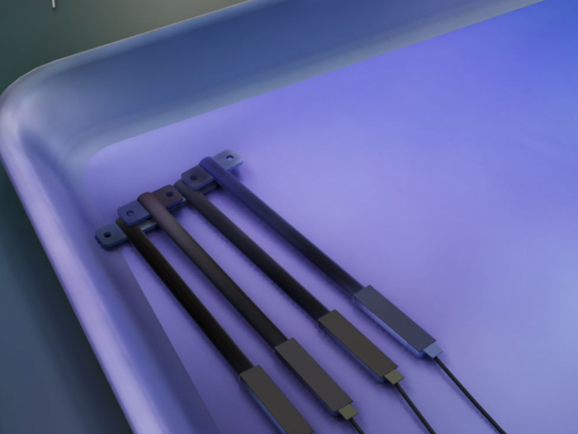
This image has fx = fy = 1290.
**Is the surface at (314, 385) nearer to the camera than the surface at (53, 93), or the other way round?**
The surface at (314, 385)

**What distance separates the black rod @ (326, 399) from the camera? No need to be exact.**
31 cm

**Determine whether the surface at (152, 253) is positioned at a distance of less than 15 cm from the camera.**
No

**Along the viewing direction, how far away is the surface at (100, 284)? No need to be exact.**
33 cm

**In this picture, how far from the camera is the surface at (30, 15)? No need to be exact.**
45 cm

